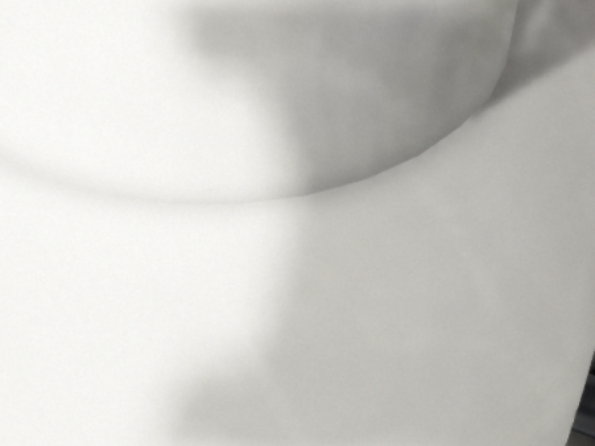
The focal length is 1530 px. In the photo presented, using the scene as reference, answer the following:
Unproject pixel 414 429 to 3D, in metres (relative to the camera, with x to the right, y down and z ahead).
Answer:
(0.006, 0.010, 0.075)

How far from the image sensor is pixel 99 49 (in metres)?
0.077

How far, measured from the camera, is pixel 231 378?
0.075 m

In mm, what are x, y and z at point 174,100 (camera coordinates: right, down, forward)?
(-6, -6, 79)

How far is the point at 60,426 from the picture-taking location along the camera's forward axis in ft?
0.238

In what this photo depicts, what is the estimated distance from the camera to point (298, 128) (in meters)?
0.082

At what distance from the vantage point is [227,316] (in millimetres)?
78

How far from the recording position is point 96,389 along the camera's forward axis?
7.4cm

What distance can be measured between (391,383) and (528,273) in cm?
1.2

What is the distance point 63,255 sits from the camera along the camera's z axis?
0.081 metres

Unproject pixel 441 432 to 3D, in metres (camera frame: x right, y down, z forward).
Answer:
(0.007, 0.010, 0.075)

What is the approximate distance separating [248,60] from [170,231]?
1.1 centimetres

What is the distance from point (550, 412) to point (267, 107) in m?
0.021

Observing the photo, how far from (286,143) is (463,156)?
1.2cm

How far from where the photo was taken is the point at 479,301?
0.081m

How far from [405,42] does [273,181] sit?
0.010 meters

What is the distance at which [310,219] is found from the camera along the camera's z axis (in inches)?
3.30

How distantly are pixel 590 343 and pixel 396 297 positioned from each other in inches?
0.44
